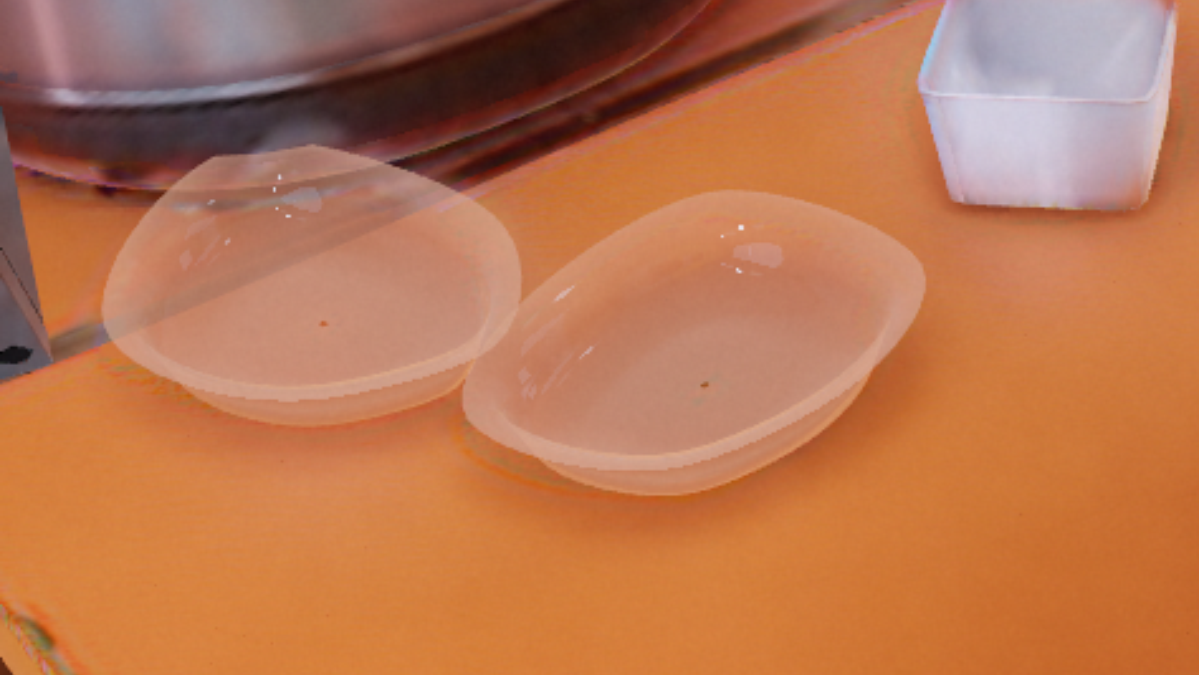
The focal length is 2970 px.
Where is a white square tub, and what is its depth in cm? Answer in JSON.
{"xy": [1094, 120], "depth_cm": 99.9}
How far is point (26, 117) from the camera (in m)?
1.083
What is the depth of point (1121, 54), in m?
1.070
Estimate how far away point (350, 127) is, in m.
1.070
